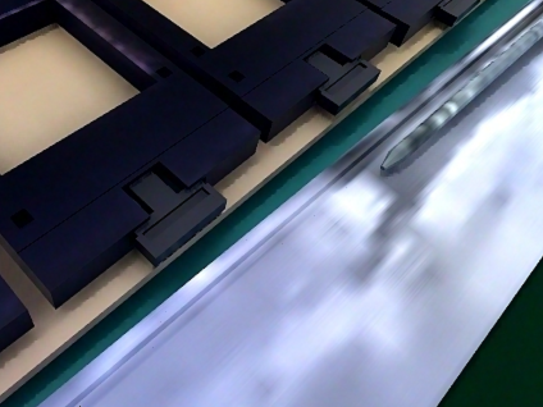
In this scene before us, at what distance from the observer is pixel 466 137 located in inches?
5.37

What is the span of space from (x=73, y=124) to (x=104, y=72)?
1.8 centimetres

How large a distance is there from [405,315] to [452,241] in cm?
2.2

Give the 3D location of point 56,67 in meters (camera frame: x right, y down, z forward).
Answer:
(-0.051, -0.033, 0.116)

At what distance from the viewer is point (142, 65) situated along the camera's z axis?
111 mm

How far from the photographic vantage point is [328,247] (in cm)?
10.9

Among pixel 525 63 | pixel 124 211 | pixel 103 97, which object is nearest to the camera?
pixel 124 211

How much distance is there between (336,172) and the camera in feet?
0.397

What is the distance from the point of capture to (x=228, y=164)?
0.105 meters

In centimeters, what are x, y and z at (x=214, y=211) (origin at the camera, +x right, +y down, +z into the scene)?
(-1.1, 0.1, 9.7)

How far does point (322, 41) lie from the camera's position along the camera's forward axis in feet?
0.421

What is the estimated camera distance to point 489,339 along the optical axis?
0.381 ft

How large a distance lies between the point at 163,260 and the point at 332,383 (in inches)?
1.43

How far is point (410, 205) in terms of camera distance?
12.0 centimetres

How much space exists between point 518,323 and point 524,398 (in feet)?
0.051

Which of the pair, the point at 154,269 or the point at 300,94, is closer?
the point at 154,269

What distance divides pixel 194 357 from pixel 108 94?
62 millimetres

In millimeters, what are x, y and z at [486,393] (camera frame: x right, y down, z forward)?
(40, 36, 109)

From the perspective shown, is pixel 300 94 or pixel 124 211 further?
pixel 300 94

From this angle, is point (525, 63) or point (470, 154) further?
point (525, 63)

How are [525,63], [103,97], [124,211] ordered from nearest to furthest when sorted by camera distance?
[124,211] → [103,97] → [525,63]

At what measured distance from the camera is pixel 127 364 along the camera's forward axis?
0.088 meters

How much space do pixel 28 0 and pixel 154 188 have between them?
2.54 inches
